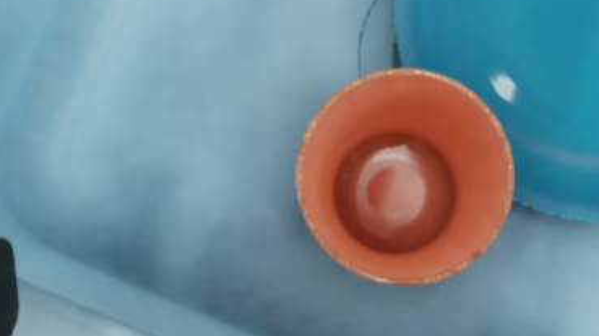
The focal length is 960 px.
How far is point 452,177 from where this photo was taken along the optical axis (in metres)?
0.226

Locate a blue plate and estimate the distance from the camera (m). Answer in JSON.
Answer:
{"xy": [594, 60], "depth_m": 0.228}

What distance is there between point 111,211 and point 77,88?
31 millimetres

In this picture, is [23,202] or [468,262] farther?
[23,202]

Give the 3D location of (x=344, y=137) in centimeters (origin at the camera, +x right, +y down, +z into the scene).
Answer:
(1.0, -0.7, 21.2)

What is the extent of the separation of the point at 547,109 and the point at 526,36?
1.8cm

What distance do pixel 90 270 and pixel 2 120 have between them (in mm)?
40

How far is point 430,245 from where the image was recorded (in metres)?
0.220

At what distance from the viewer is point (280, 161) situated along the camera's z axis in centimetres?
23.4

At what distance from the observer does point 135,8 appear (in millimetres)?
238

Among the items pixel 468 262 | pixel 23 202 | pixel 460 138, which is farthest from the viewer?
pixel 23 202

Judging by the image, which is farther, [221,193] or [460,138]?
[221,193]

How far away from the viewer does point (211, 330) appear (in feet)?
0.672

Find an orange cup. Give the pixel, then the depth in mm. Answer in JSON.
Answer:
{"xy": [403, 192], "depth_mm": 229}

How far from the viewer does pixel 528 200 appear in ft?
0.721

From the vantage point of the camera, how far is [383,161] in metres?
0.230

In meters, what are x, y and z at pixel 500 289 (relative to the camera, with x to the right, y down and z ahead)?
(0.048, 0.029, 0.228)

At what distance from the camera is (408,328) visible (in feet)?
0.746

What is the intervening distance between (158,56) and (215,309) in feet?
0.207
